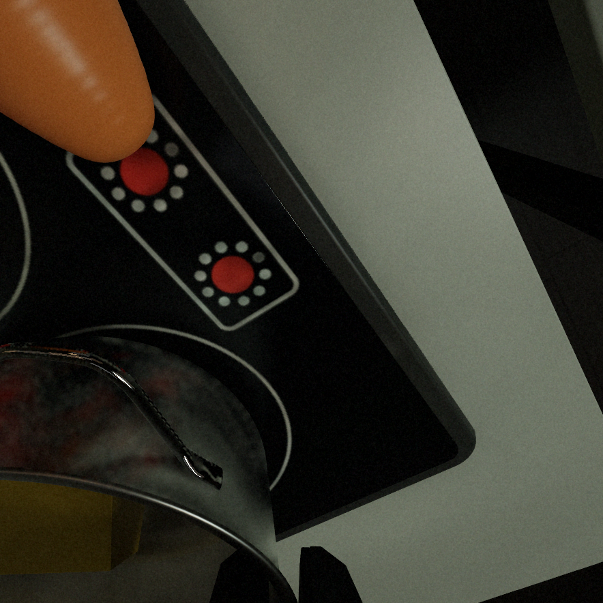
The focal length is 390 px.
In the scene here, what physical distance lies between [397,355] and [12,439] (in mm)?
106

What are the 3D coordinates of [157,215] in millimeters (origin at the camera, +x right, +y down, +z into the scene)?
(-39, -23, 96)

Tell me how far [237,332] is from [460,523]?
14.5 cm

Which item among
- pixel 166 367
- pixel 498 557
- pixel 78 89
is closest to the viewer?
pixel 78 89

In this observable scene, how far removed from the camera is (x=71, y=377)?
3.56 inches

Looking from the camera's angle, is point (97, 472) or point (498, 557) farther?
point (498, 557)

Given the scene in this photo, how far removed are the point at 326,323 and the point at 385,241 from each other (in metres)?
0.03

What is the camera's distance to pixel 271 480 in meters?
0.16

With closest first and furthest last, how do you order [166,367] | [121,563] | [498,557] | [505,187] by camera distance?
1. [166,367]
2. [121,563]
3. [498,557]
4. [505,187]

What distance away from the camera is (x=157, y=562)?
16.0 centimetres

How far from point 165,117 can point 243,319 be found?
0.06 metres

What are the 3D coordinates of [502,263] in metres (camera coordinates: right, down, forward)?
(0.058, -0.013, 0.124)

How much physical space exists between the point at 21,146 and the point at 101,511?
0.10m

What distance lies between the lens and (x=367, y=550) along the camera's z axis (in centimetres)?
20.2

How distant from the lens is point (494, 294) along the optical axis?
5.10 inches

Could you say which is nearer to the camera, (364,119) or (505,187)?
(364,119)

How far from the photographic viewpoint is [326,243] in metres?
0.11

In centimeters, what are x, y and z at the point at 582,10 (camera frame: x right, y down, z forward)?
(13.5, -14.4, 19.2)

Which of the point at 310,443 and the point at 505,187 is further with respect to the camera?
the point at 505,187

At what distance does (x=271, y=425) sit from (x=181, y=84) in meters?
0.11

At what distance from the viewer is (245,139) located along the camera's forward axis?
9.0 cm

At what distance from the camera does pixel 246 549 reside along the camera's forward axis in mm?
84

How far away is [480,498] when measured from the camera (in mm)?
188
